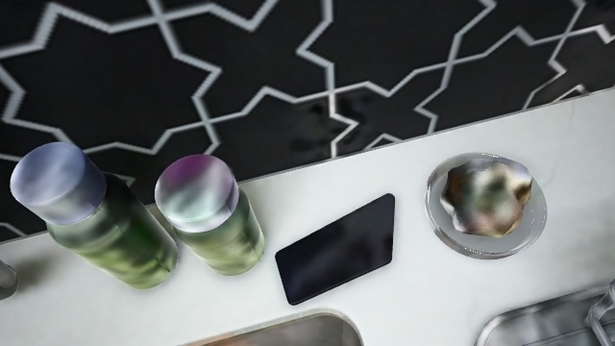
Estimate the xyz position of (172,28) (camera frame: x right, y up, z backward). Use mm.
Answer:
(-87, 94, -281)

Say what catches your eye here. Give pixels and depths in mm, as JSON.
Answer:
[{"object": "dish rack", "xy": [588, 322], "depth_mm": 352}, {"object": "black slab", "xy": [331, 261], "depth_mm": 400}, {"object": "scourer", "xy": [474, 195], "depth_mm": 370}, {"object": "green bottle", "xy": [224, 235], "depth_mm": 333}]

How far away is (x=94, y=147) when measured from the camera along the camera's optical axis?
1.169 ft

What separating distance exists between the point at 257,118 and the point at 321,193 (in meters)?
0.111

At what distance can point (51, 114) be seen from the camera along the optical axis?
0.316 metres

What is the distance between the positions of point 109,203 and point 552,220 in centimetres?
38.6

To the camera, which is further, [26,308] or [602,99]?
[602,99]

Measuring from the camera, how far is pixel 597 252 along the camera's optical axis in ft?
1.288

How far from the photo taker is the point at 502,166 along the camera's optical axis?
0.372m

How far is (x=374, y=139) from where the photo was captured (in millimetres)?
451

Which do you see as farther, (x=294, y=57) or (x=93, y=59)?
(x=294, y=57)

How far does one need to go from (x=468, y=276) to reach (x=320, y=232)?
0.457 ft

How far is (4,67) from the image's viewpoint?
0.275m

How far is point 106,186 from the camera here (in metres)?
0.302

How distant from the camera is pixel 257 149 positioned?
0.414 meters

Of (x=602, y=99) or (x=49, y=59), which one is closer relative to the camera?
(x=49, y=59)

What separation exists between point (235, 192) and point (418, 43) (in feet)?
0.613

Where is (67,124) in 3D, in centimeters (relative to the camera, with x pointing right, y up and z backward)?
(-18.1, 3.7, -32.8)
